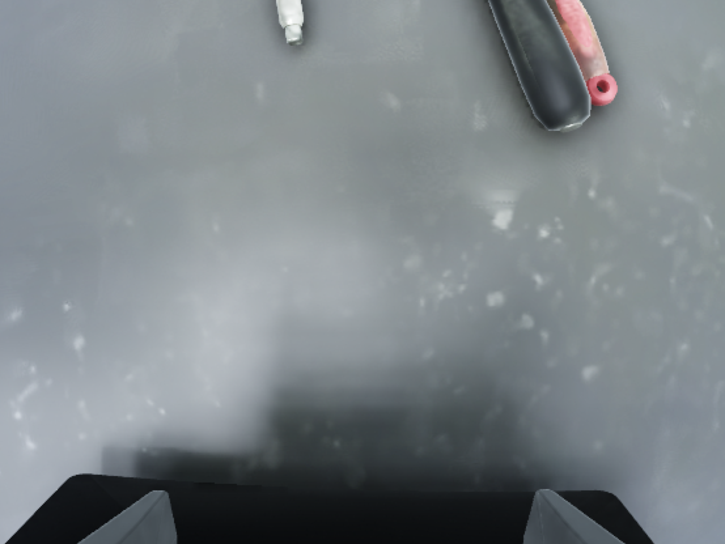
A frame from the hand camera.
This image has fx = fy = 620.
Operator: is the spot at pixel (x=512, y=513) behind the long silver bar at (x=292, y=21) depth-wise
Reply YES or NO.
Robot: NO.
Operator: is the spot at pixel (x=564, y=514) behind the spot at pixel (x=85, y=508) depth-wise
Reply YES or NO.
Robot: NO.
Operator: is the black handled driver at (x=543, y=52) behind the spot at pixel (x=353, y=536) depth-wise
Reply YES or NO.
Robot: YES.
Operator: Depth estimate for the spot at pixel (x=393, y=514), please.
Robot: 20.6cm.
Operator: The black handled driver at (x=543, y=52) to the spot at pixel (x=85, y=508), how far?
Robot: 24.8cm.
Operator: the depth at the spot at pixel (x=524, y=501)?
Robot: 21.7cm.
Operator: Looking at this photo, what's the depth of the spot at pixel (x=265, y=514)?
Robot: 20.2cm.
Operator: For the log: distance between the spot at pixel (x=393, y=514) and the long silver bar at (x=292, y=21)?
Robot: 20.2cm.
